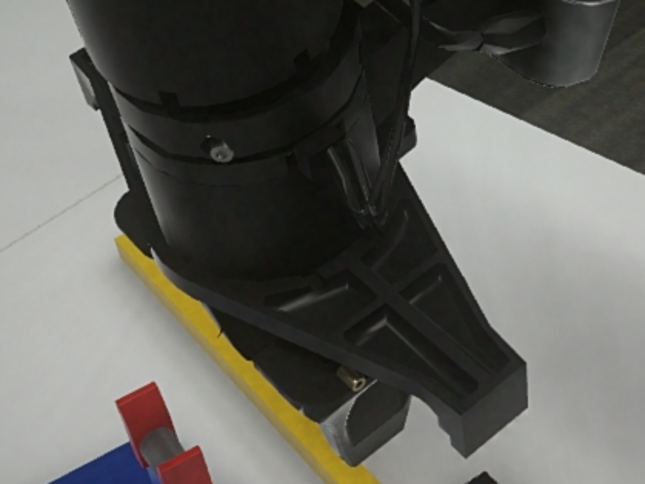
Is the spot at pixel (337,225) farther from the camera than the spot at pixel (59,440), or is it the other way around?
The spot at pixel (59,440)

closer to camera: the spot at pixel (379,316) or the spot at pixel (17,372)?
The spot at pixel (379,316)

Range to the spot at pixel (259,134), in mm?
About 273 millimetres

At what distance from the camera does the spot at pixel (610,339) appear, in mm?
About 533 millimetres

Range to the spot at pixel (465,356), in mm?
About 288 millimetres

